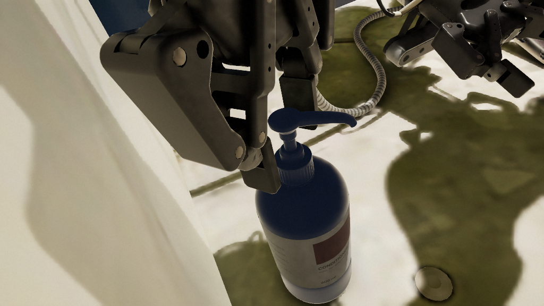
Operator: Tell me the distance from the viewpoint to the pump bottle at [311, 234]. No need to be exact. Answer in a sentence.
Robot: The distance from the camera to the pump bottle at [311, 234] comes out to 21 cm.
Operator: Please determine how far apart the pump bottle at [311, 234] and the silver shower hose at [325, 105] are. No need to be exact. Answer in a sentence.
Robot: From the pump bottle at [311, 234] to the silver shower hose at [325, 105] it is 24 cm.
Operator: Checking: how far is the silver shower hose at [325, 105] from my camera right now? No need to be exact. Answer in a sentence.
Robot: The distance from the camera to the silver shower hose at [325, 105] comes out to 42 cm.
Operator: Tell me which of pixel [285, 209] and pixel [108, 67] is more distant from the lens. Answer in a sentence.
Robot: Given pixel [285, 209] and pixel [108, 67], the farther one from the lens is pixel [285, 209].
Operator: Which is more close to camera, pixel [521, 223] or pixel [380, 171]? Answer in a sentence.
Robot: Looking at pixel [521, 223] and pixel [380, 171], what sits nearer the lens is pixel [521, 223].
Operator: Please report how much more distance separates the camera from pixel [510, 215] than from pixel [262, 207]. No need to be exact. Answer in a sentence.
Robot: Compared with pixel [262, 207], pixel [510, 215] is farther from the lens by 10 cm.
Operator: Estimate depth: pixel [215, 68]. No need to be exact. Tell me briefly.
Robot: The image puts pixel [215, 68] at a depth of 14 cm.
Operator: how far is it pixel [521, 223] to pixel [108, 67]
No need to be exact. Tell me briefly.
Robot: Straight-line distance, pixel [521, 223] to pixel [108, 67]: 39 cm.
